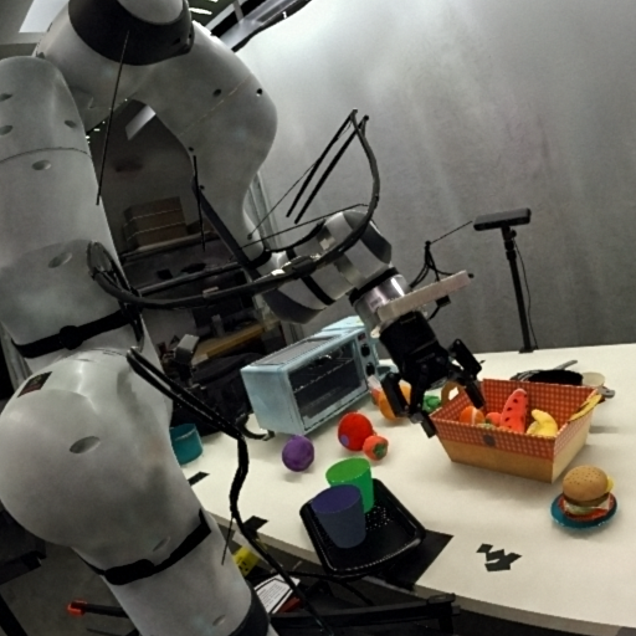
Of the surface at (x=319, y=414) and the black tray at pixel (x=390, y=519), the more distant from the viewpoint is the surface at (x=319, y=414).
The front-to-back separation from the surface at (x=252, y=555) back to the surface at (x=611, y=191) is 61cm.
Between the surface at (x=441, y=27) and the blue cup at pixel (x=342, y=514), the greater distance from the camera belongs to the surface at (x=441, y=27).
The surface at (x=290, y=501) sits 81cm from the camera.
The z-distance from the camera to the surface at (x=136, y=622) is 28cm.
